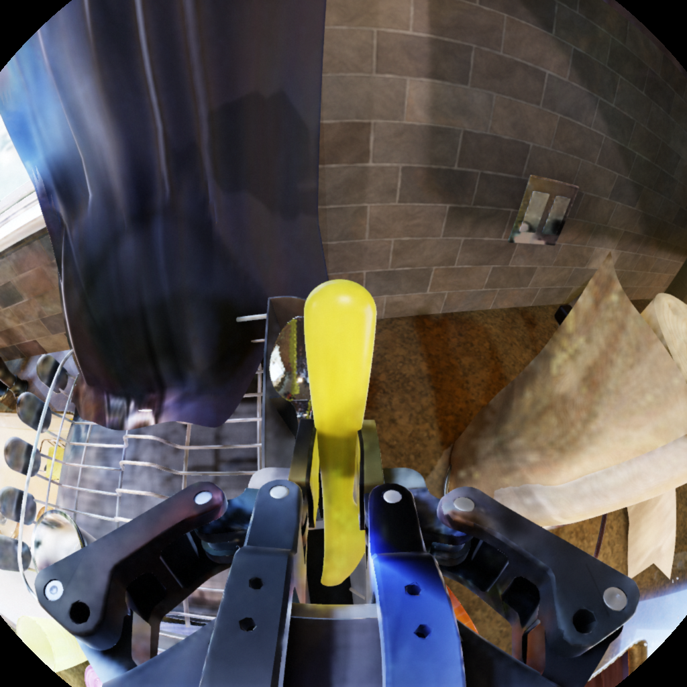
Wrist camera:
**Could you estimate how far the yellow utensil at (329, 333) is from the camera, in millimetres?**
93 mm

**Range to point (628, 461), in millimetres?**
94 mm

**Does point (568, 477) lie farther from the camera than point (394, 639)?**
Yes

**Given point (678, 392) and point (549, 333), return the one farther from the camera.**
Point (549, 333)

**Using depth, how far is point (628, 461) from point (549, 333), in millimetres?**
427 mm

**the depth at point (292, 310), in millimetres?**
292 mm

